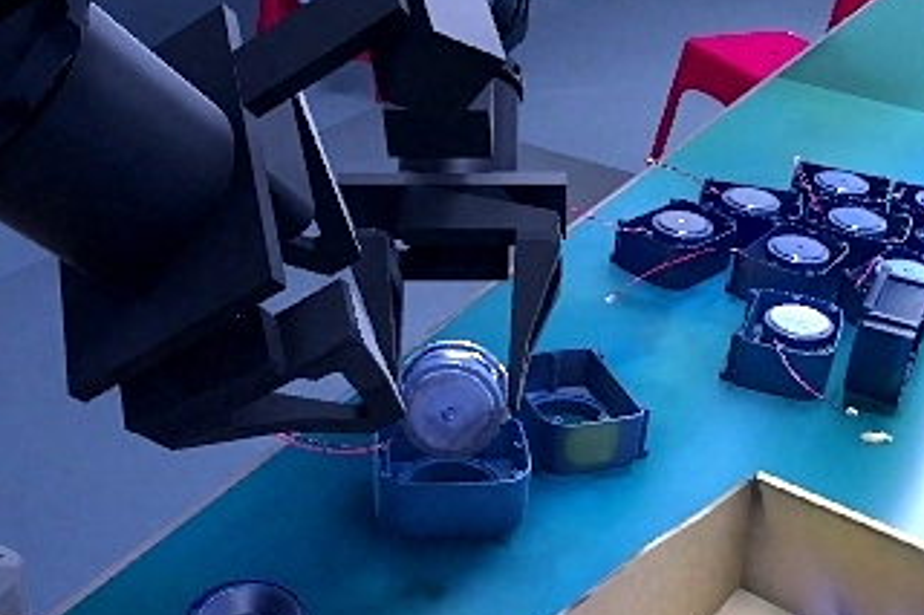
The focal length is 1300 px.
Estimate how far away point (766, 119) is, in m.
1.278
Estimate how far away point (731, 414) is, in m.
0.801
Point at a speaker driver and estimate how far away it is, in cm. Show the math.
Position in the image: (457, 422)
Endpoints: (448, 340), (457, 458)
Apparent span = √((457 - 448)² + (458 - 340)²) = 118 px
True span ≈ 5.3 cm
Depth = focal length × true span / apparent span = 1300 × 5.3 / 118 = 58.4 cm
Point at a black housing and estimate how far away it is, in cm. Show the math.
Position in the image: (890, 339)
Endpoints: (857, 328), (917, 344)
Apparent span = √((917 - 857)² + (344 - 328)²) = 62 px
True span ≈ 3.7 cm
Depth = focal length × true span / apparent span = 1300 × 3.7 / 62 = 77.6 cm
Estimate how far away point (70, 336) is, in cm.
34.1
